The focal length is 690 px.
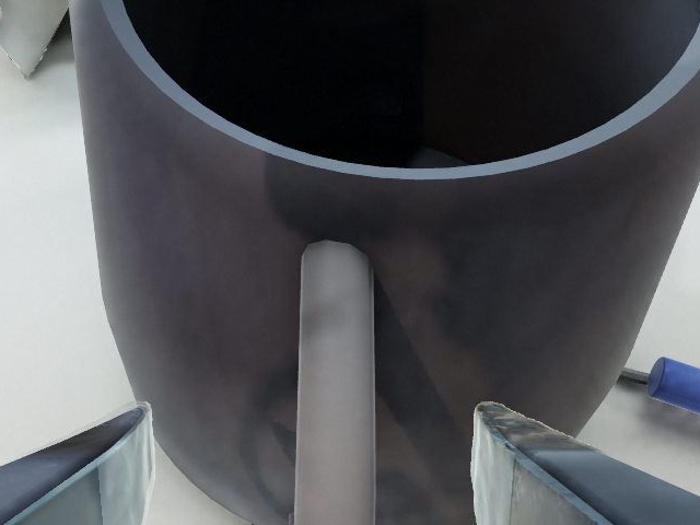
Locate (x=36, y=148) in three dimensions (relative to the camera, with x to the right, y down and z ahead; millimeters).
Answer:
(-130, -48, 283)

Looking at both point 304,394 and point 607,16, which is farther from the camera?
point 607,16

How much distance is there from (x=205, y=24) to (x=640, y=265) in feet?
0.42

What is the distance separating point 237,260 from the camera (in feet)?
0.34

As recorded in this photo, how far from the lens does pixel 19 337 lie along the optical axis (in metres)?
0.25

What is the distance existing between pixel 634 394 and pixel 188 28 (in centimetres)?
18.7

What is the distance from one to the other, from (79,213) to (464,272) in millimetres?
212

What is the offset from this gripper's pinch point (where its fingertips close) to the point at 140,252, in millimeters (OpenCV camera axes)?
(-32, -29, 20)

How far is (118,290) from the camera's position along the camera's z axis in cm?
15.0

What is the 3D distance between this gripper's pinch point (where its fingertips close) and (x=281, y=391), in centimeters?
2.9

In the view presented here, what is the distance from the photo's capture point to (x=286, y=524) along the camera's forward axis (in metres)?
0.20

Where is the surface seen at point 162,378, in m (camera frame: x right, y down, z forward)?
(-0.044, 0.027, 0.160)

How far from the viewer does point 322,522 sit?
0.268 feet

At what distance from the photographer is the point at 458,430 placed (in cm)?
14.0

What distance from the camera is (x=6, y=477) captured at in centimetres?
7.1

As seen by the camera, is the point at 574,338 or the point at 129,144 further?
the point at 574,338

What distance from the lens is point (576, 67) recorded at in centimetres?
18.8

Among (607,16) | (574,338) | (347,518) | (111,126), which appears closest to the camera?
(347,518)

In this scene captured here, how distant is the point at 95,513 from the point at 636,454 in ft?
0.66

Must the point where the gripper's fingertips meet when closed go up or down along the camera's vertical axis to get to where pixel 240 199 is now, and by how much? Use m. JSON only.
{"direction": "up", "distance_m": 0.036}

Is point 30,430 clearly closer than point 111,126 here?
No

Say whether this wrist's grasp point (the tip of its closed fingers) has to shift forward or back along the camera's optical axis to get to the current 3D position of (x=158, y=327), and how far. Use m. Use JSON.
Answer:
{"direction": "forward", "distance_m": 0.037}

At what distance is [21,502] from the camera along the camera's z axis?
0.07m

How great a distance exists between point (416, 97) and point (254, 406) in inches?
5.78

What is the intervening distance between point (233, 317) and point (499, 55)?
0.13m

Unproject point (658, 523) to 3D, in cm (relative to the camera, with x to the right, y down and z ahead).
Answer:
(2.6, 2.2, 6.0)

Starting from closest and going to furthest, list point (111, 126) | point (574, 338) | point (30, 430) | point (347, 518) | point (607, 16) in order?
point (347, 518)
point (111, 126)
point (574, 338)
point (607, 16)
point (30, 430)
